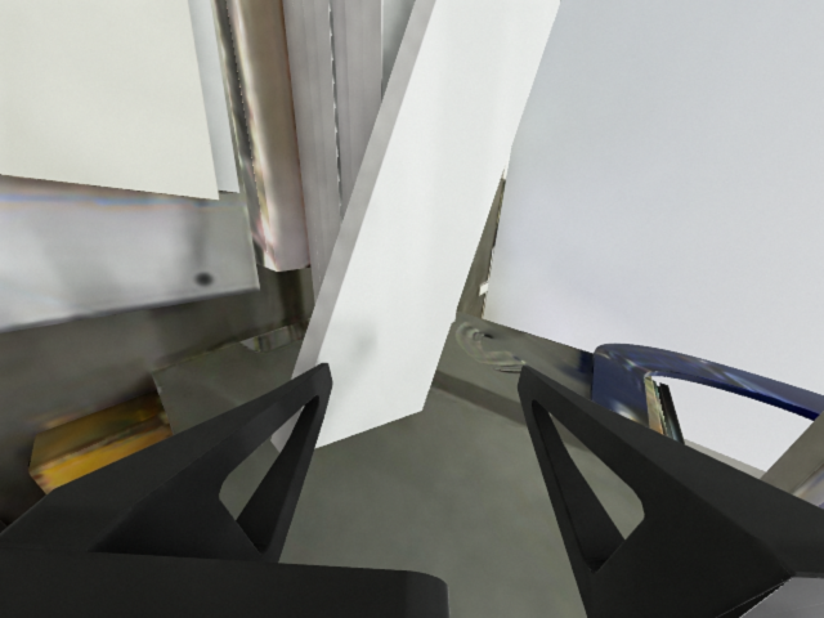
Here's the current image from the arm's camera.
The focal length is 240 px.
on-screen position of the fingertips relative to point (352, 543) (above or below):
above
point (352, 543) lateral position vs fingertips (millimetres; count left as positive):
+67
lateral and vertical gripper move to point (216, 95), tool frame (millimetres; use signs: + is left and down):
+107, -120
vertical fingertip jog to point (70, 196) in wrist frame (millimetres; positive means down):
-74
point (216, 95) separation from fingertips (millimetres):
174
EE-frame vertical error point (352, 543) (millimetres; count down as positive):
+242
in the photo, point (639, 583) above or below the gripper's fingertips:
below
